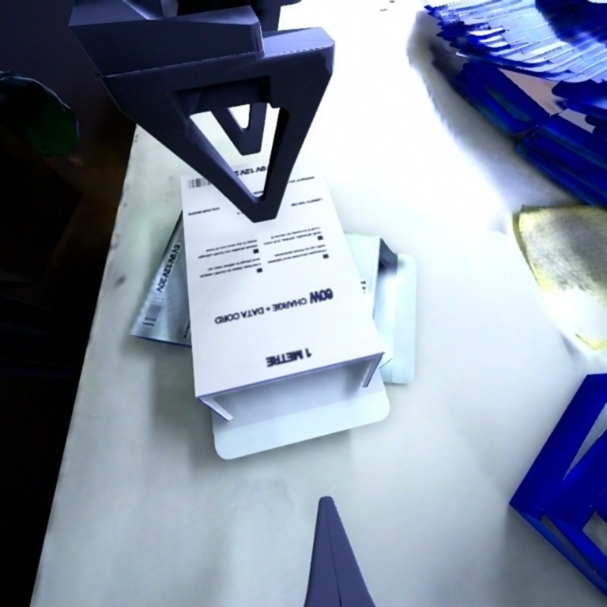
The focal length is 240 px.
[request] Tell me the distance from the viewpoint to the surface at (204, 307).
a: 5.4 inches
b: 8.9 inches
c: 3.2 inches
d: 2.0 inches
[reply] a
[request] Let me know the depth of the surface at (32, 141).
a: 22.3 inches
b: 32.2 inches
c: 46.3 inches
d: 15.5 inches
[reply] c
[request] I'd like the distance from the camera to the surface at (201, 59).
a: 2.6 inches
b: 3.7 inches
[reply] a
[request] Check whether the distance from the camera to the surface at (568, 519) is below 3 inches.
a: Yes
b: No
[reply] b
[request] Which of these two is further from the camera: the surface at (7, 95), the surface at (557, 167)?
a: the surface at (557, 167)
b: the surface at (7, 95)
[reply] b
